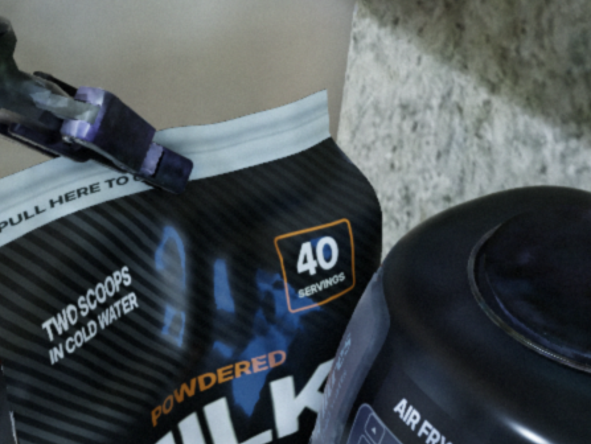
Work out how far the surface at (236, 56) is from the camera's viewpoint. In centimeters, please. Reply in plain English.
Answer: The depth is 76.7 centimetres.
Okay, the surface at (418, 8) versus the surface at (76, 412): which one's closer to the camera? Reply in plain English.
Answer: The surface at (76, 412) sits closer.
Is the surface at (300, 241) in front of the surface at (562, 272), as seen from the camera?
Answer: no
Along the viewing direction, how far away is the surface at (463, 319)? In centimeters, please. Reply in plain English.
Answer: Its depth is about 47.7 centimetres.
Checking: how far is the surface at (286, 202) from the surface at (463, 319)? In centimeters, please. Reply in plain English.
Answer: About 19.6 centimetres apart.
